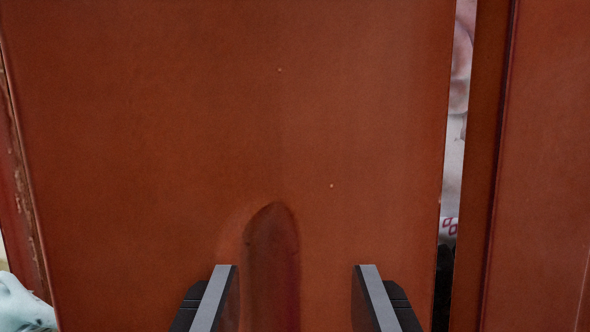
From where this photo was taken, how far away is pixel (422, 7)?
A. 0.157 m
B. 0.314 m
A. 0.157 m

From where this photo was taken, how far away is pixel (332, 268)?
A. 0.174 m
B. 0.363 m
A. 0.174 m

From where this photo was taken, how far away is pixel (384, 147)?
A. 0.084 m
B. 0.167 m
B. 0.167 m

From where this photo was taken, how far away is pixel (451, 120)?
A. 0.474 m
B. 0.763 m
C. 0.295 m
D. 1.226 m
C. 0.295 m

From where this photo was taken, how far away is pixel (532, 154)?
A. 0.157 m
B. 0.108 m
A. 0.157 m

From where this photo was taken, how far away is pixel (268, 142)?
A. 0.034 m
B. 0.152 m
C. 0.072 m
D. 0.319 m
B. 0.152 m

